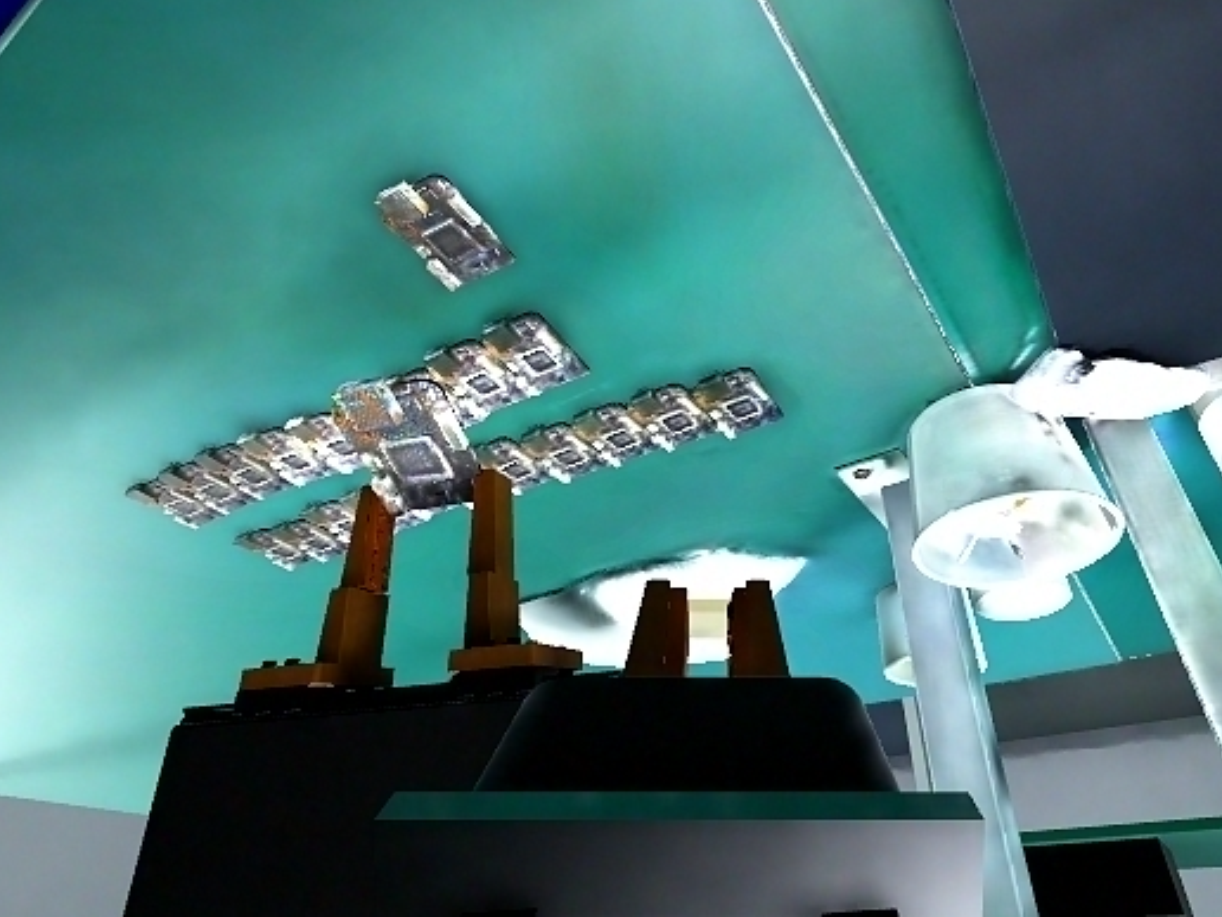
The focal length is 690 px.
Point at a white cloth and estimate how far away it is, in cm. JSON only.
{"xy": [1163, 389], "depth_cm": 34.2}
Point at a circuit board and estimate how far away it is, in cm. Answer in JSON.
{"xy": [413, 439], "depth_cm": 22.7}
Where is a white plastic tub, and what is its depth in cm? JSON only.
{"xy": [981, 425], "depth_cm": 37.3}
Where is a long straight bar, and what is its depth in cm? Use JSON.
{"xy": [1173, 546], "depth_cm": 35.4}
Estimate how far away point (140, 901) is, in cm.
18.5
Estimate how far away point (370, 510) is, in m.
0.238
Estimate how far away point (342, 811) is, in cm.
18.4
